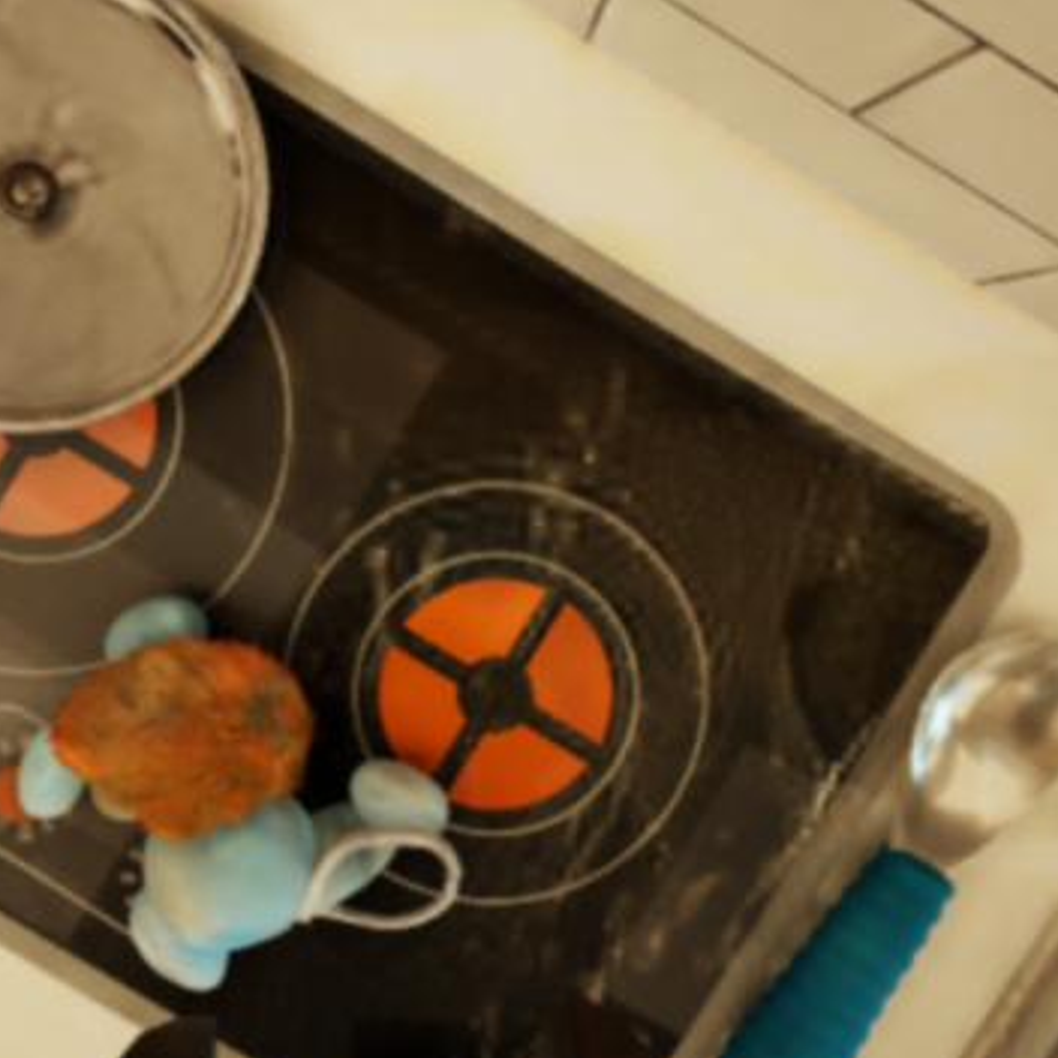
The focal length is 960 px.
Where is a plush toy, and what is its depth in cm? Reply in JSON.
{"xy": [214, 770], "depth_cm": 17.4}
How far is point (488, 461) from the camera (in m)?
0.20
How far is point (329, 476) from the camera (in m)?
0.20
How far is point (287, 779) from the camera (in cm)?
19.2
